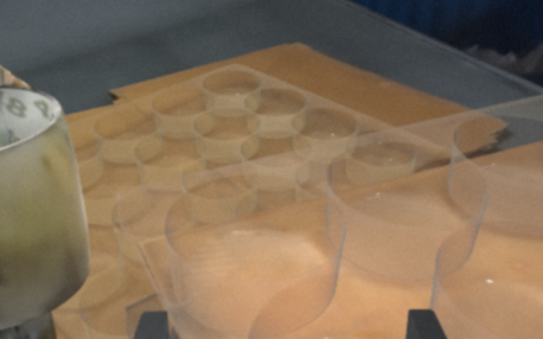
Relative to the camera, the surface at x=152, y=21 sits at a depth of 1.61 m.
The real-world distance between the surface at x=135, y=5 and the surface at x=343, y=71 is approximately 0.76 m.
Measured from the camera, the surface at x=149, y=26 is 1.58 m away.
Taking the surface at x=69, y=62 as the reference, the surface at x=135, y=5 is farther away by 0.38 m.
